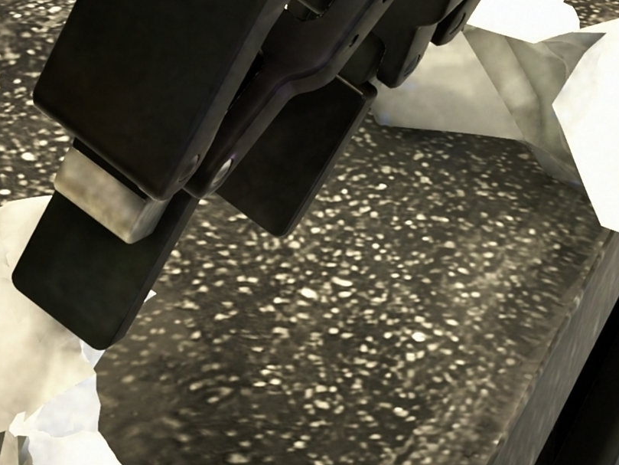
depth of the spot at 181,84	34.3 centimetres
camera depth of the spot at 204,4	33.7 centimetres
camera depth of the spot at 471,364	56.4 centimetres
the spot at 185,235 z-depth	60.6 centimetres
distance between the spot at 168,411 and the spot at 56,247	15.5 centimetres
